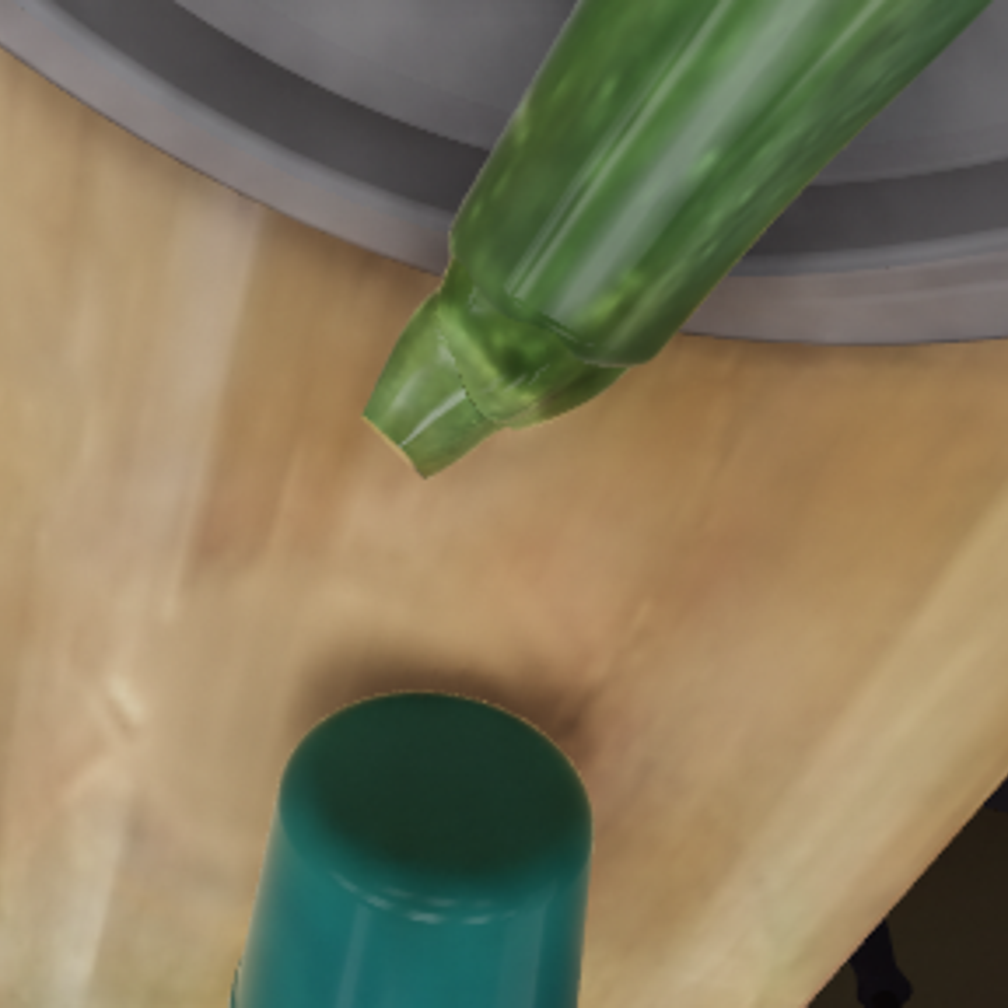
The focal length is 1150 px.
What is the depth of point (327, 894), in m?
0.19
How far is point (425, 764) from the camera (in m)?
0.21
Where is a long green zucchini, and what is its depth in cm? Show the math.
Location: (533, 243)
Opposite edges: (535, 76), (734, 265)
Apparent size = √((734 - 535)² + (265 - 76)²) = 274 px
Physical size ≈ 3.3 cm
Distance from the camera = focal length × physical size / apparent size = 1150 × 3.3 / 274 = 13.9 cm
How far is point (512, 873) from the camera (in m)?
0.19
